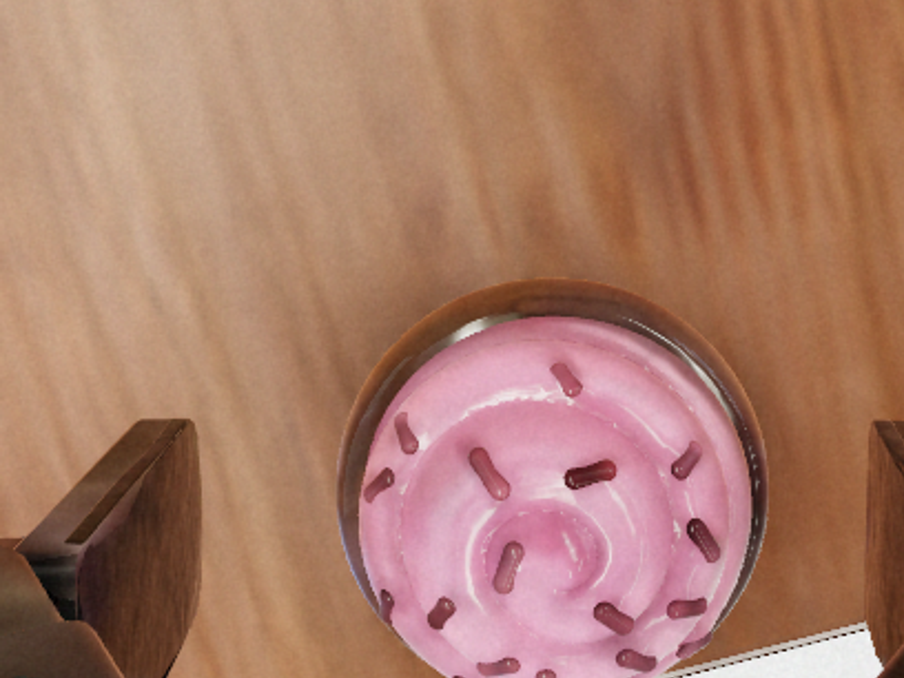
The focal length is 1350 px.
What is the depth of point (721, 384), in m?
0.15
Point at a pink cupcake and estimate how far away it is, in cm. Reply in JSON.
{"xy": [486, 524], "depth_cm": 13.6}
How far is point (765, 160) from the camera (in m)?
0.18
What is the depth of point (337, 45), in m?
0.17
